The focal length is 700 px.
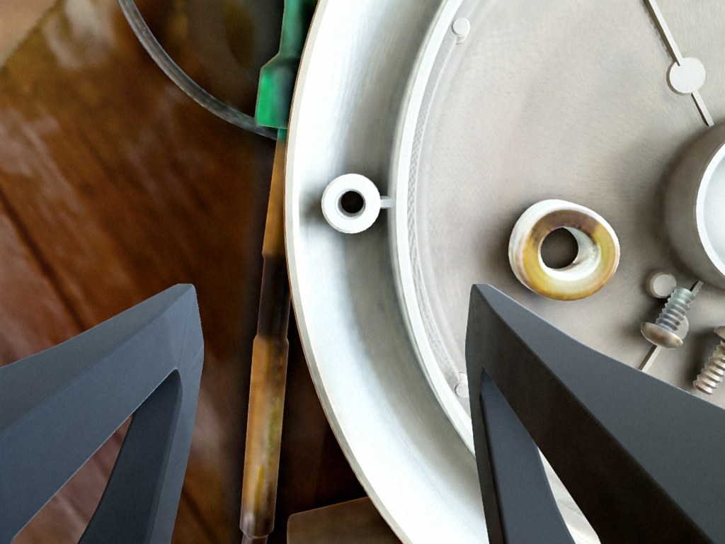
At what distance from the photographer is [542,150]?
151 millimetres

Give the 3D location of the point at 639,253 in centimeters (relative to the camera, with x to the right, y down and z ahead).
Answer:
(6.1, -0.4, 15.3)

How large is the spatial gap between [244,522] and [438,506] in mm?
55

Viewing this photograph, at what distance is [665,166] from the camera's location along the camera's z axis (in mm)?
151

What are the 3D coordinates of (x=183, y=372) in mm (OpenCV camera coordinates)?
(-27, 15, 104)

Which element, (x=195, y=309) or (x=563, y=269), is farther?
(x=563, y=269)

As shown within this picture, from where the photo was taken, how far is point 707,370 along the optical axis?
152mm

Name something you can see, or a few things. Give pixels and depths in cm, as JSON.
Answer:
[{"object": "silver screw", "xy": [666, 338], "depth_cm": 14.7}, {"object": "small bushing", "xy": [600, 259], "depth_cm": 14.4}]

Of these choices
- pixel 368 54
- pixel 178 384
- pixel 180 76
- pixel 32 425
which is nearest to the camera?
pixel 32 425

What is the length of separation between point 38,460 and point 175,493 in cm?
4.2

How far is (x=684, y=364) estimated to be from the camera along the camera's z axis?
156 mm

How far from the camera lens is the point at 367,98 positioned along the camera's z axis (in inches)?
5.39

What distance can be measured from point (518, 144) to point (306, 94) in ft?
0.18

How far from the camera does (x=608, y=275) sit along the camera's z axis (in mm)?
144

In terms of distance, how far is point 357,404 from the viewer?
0.14 meters

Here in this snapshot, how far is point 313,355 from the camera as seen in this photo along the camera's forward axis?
0.12 meters

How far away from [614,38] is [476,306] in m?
0.08

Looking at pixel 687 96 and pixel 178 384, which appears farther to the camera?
pixel 687 96
